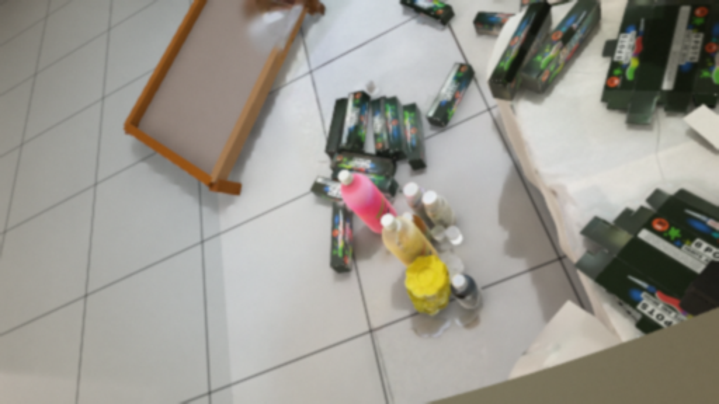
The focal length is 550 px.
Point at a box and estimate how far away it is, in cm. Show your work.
Pixel: (455, 94)
Opposite edges: (434, 124), (467, 64)
Apparent span = √((467 − 434)² + (124 − 64)²) = 68 px
True span ≈ 16.6 cm
Distance = focal length × true span / apparent span = 550 × 16.6 / 68 = 134.3 cm
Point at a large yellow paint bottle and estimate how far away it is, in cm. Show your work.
Pixel: (400, 239)
Opposite edges: (396, 256), (422, 232)
Apparent span = √((422 − 396)² + (256 − 232)²) = 35 px
True span ≈ 6.6 cm
Distance = focal length × true span / apparent span = 550 × 6.6 / 35 = 103.7 cm
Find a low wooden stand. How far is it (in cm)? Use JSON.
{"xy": [214, 39], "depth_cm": 176.1}
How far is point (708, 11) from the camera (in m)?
0.80
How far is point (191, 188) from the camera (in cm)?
157.2
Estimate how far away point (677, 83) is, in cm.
76.1
